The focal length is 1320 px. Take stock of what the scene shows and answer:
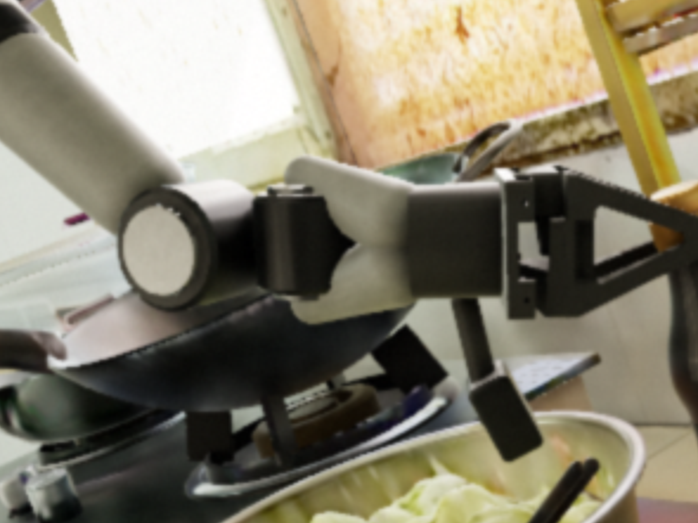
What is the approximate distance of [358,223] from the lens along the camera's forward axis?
2.129 ft

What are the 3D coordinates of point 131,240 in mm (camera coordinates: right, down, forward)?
(-110, -10, 677)

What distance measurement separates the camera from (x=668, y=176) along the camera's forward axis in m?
0.737

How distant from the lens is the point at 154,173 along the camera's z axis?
2.263ft

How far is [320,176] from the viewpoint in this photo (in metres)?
0.668

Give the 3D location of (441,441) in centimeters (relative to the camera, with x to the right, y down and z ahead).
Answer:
(5.4, 10.5, 76.7)

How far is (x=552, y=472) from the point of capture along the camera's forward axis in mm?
725

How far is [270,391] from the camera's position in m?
0.907

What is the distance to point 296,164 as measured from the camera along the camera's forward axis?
68.0 centimetres

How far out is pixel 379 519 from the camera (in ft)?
2.350

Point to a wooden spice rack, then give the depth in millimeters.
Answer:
(640, 34), 722 millimeters
